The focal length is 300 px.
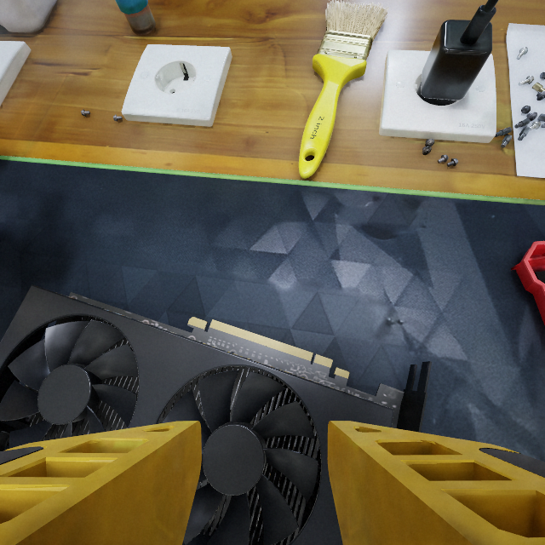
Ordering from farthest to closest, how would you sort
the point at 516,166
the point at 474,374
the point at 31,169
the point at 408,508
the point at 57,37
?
the point at 57,37
the point at 31,169
the point at 516,166
the point at 474,374
the point at 408,508

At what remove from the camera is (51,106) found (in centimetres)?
29.4

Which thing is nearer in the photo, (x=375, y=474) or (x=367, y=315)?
(x=375, y=474)

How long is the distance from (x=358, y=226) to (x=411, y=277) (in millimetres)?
51

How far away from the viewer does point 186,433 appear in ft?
0.225

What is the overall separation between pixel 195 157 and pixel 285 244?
0.115m

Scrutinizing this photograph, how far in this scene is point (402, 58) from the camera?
25.6 cm

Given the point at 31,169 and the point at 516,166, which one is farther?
the point at 31,169

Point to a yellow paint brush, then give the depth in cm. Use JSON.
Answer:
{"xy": [338, 60], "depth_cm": 26.1}

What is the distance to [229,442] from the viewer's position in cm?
15.4

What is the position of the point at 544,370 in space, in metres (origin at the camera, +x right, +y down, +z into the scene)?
(0.163, 0.058, 0.181)

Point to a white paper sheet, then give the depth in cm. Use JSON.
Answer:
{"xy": [529, 161], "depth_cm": 22.6}

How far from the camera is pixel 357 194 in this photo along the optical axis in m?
0.229

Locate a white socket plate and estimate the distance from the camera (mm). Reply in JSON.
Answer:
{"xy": [188, 76], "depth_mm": 293}

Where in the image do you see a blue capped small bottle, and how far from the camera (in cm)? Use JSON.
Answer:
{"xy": [135, 20], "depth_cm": 30.0}

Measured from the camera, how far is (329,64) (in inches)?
10.28

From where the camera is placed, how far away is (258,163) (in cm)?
25.1

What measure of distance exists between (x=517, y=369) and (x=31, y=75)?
0.492 meters

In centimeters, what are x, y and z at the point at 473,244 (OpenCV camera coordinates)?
(13.8, -1.9, 20.9)

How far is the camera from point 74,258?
23.5 cm

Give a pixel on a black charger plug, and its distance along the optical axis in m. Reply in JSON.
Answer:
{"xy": [462, 60], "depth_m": 0.205}

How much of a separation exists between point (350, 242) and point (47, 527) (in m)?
0.210
